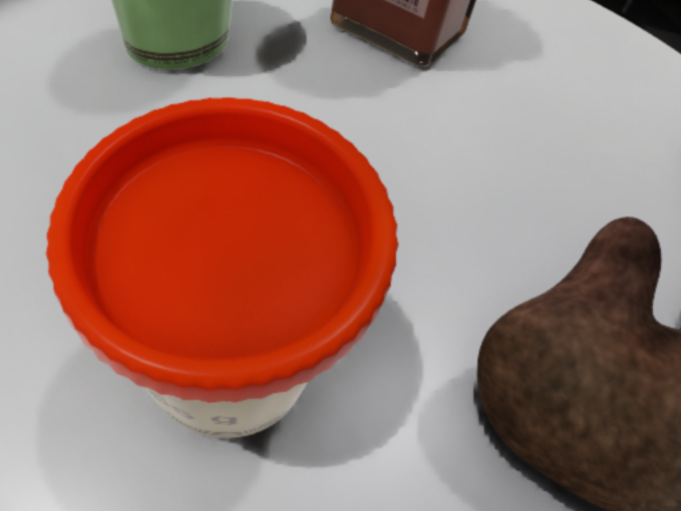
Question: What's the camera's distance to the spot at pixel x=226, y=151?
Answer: 9.2 cm

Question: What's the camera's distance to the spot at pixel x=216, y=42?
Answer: 17.3 cm

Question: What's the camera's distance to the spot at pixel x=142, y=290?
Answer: 7.5 cm

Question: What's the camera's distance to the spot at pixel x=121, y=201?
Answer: 8.3 cm

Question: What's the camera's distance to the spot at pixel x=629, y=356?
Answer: 9.2 cm

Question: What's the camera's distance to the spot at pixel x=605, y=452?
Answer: 9.1 cm

